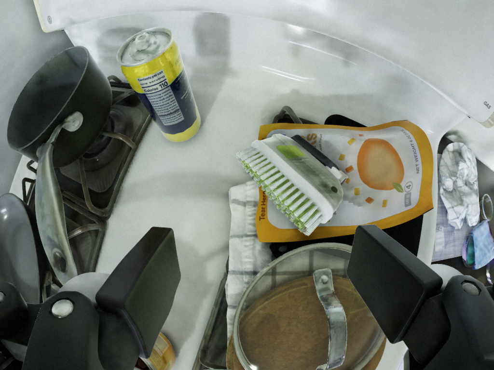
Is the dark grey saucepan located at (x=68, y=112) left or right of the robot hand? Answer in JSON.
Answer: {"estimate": "left"}
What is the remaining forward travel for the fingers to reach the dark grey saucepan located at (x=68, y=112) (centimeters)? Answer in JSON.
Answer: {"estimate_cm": 11}
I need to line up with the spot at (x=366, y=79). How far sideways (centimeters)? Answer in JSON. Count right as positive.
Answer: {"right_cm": 16}
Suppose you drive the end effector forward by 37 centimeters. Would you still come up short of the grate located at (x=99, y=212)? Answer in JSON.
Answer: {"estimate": false}
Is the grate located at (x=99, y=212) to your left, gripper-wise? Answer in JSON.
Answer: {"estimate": true}
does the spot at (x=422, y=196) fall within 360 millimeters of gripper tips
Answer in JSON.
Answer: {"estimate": true}
